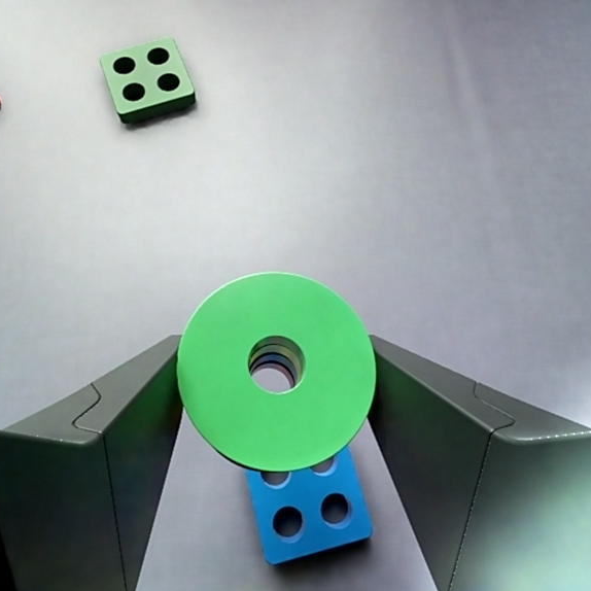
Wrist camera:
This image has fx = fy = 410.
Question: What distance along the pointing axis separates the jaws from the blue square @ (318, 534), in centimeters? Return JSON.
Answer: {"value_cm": 2.0}

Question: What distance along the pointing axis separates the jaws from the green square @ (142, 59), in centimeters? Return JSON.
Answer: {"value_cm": 17.2}

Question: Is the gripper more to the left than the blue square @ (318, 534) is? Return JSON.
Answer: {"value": true}

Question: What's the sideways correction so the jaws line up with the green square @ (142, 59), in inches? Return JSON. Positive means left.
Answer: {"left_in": 2.4}

